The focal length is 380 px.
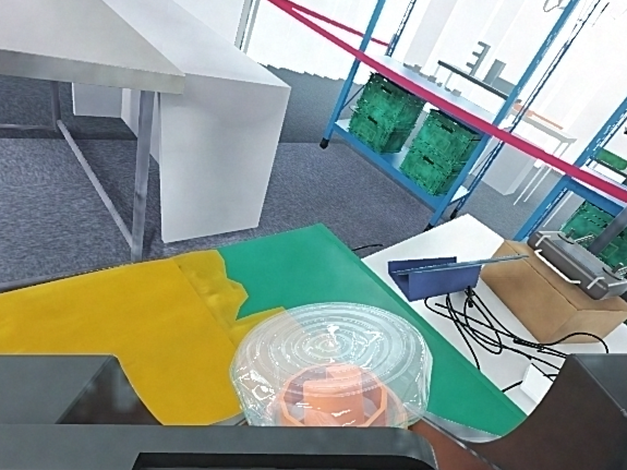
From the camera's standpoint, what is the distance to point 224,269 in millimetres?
605

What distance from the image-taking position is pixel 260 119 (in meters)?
1.542

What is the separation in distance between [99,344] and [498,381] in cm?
60.8

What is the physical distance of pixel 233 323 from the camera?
1.739ft

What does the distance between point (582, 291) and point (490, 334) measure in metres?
0.228

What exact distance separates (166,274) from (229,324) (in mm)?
117

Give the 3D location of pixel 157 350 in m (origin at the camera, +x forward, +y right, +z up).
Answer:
(0.453, -0.183, -0.135)

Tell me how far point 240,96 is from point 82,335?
1.174m

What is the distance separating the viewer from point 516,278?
0.833m

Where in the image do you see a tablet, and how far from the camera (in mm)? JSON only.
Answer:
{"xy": [441, 278], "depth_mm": 770}

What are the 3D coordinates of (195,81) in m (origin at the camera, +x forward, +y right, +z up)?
(1.282, -0.399, 0.521)

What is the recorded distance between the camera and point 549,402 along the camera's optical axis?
0.177 feet

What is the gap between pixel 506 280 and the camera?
85.3cm

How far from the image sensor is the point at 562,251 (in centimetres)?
81.9

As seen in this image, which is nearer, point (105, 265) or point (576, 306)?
point (576, 306)

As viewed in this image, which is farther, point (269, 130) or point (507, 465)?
point (269, 130)

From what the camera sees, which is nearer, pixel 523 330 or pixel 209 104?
pixel 523 330

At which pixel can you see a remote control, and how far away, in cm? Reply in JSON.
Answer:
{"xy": [563, 250], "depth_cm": 82.1}

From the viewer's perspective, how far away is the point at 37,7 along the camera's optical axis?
3.744 ft
